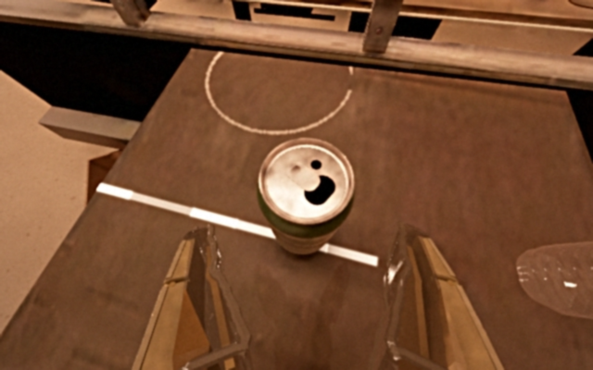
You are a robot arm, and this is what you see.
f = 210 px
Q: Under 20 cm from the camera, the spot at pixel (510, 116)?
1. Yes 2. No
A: 2.
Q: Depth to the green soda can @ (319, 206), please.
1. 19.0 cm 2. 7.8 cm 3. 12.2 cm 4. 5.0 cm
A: 3.
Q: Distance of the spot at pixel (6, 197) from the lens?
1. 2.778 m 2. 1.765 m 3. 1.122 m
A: 3.
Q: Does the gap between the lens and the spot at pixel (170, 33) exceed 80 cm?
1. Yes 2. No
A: 2.
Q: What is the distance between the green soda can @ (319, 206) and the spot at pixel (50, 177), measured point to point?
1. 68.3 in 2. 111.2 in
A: 1.
